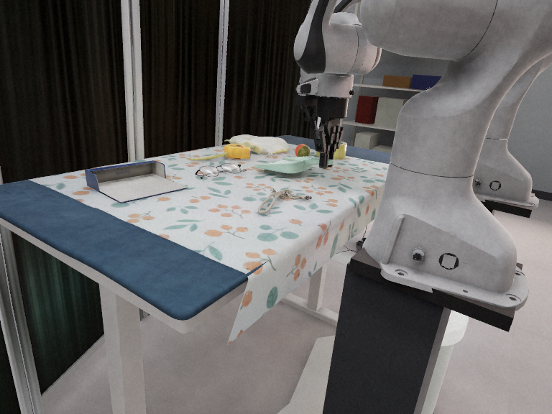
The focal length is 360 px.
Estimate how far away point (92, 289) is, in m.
1.19
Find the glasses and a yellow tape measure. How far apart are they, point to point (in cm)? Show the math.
Glasses: pixel (214, 172), depth: about 91.4 cm
Yellow tape measure: pixel (241, 153), depth: about 110.0 cm
Difference across the image: about 9.0 cm
Depth difference = 110.0 - 91.4 = 18.6 cm
Straight-line distance = sqrt(difference across the image^2 + depth difference^2) = sqrt(9.0^2 + 18.6^2) = 20.7 cm
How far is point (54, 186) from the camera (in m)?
0.75
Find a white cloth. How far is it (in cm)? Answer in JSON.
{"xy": [255, 141], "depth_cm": 123.3}
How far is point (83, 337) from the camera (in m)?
1.18
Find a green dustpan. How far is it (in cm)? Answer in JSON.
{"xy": [297, 164], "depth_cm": 93.3}
